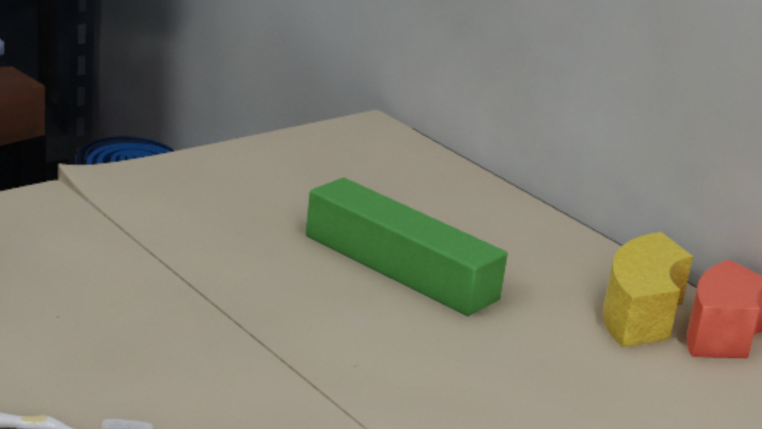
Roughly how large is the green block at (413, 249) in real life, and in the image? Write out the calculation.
Real size: about 20.0 cm
Endpoints: (309, 202), (502, 290)
Size in pixels = sqrt((502 - 309)^2 + (290 - 202)^2) = 212 px
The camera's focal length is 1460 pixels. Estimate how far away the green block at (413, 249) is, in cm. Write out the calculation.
Depth = focal length * real size / size in pixels = 1460 * 20.0 / 212 = 137.7 cm
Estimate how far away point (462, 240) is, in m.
1.281
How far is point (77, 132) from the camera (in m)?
2.239
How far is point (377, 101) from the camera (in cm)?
167.6
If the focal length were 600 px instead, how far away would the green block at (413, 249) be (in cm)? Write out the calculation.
Depth = focal length * real size / size in pixels = 600 * 20.0 / 212 = 56.6 cm
